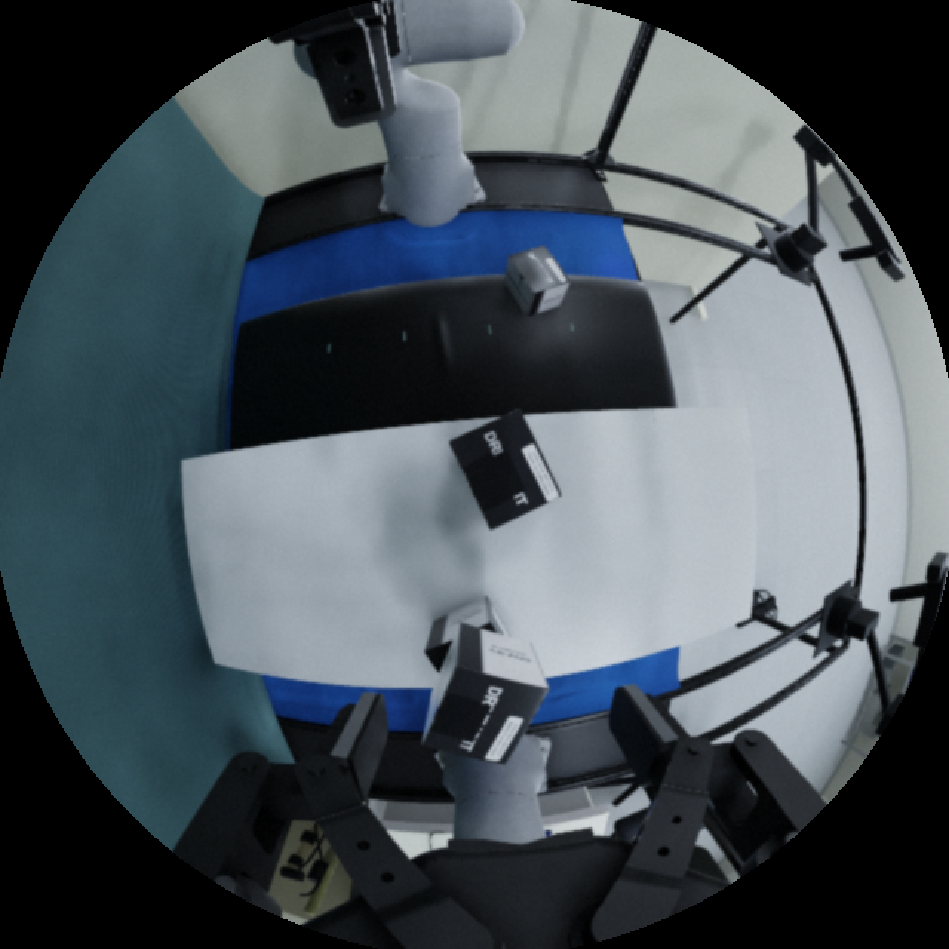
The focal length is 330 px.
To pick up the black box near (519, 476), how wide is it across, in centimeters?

4.6 cm

